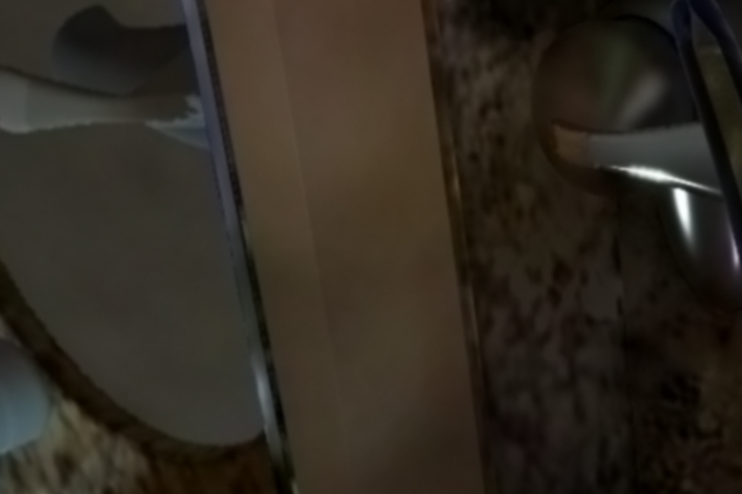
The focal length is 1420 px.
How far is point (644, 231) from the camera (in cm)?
47.5
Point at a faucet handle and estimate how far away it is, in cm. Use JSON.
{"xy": [600, 145], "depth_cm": 32.6}
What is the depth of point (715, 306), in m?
0.459
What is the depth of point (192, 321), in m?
0.367
